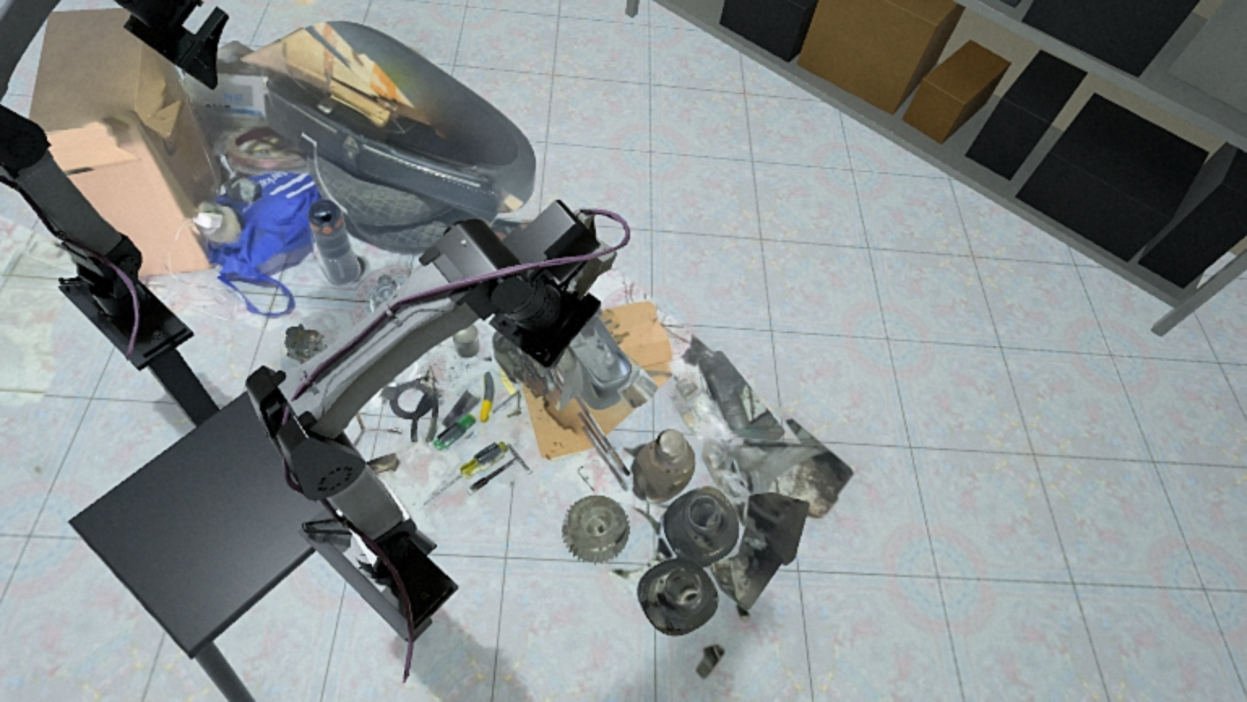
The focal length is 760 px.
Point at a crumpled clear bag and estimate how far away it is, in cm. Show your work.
Pixel: (728, 475)
Opposite edges: (707, 438), (738, 500)
Size in pixels = √((738 - 707)² + (500 - 438)²) = 69 px
Real size ≈ 14.7 cm
Distance from the camera = focal length × real size / size in pixels = 760 × 14.7 / 69 = 161.9 cm
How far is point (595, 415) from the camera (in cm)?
167.7
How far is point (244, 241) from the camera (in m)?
1.742
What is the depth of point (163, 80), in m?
1.621
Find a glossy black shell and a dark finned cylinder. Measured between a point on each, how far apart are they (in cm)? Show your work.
Glossy black shell: at (481, 176), depth ≈ 165.9 cm
Dark finned cylinder: at (699, 517), depth ≈ 149.8 cm
Difference across the image ≈ 84.5 cm
Depth difference = 165.9 - 149.8 = 16.1 cm
Total distance = √(difference across the image² + depth difference²) = √(84.5² + 16.1²) = 86.0 cm
